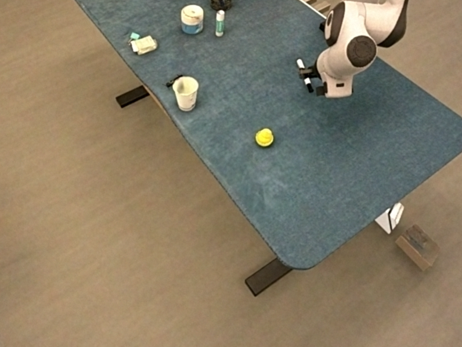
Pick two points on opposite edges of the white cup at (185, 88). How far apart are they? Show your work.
Real span ≈ 10.4 cm
Opposite edges: (185, 76), (185, 111)
Apparent span = 111 − 76 = 35 px
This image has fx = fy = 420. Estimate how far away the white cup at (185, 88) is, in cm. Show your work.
Distance from the camera = focal length × real span ÷ apparent span = 420 × 10.4 ÷ 35 = 124.8 cm
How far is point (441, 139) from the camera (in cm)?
120.2
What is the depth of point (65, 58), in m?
2.542
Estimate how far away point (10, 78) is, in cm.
244.6
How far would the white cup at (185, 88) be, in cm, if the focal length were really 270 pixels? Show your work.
Distance from the camera = focal length × real span ÷ apparent span = 270 × 10.4 ÷ 35 = 80.2 cm
